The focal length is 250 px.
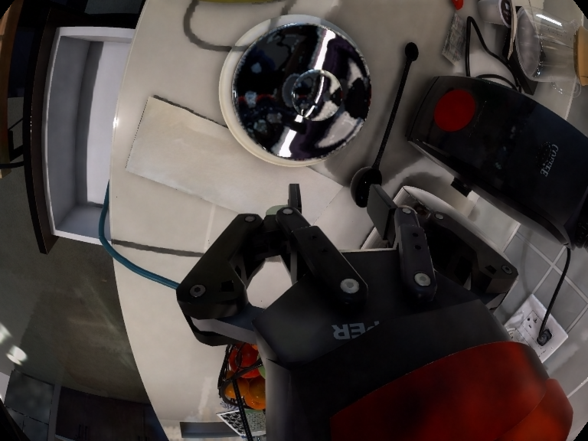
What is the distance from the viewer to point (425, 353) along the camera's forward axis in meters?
0.032

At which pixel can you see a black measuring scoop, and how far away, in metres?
(362, 188), 0.296 metres

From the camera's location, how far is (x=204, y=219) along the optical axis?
0.265 meters

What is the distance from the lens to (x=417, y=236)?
0.092 meters

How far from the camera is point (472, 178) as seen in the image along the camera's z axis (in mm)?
188

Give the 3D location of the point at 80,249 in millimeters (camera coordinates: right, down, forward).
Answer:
(-1266, 170, 1056)

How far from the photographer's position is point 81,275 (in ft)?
3.746

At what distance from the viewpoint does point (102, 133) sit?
0.304 m

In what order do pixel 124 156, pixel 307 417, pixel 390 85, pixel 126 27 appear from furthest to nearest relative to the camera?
pixel 126 27
pixel 390 85
pixel 124 156
pixel 307 417

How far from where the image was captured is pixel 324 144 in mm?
221

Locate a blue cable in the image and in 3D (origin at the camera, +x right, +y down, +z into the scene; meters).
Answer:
(137, 271), at (-0.174, 0.056, 0.230)

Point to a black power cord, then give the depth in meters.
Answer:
[550, 305], 0.186 meters

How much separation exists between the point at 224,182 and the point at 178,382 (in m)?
0.539

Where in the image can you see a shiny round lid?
(321, 72)

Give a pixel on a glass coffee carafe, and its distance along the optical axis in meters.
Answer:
(530, 74), 0.212 meters

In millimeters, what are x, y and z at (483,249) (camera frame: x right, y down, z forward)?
(87, 13, 89)

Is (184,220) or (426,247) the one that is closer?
(426,247)

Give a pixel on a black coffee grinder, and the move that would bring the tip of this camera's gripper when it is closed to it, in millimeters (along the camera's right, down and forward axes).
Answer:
[488, 141], offset (143, -53, -6)

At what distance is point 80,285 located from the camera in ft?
3.857

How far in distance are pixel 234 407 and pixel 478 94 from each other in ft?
2.860

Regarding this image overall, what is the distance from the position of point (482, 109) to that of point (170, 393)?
0.857 m

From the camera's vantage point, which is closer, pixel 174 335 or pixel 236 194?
pixel 236 194

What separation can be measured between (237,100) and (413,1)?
241 mm
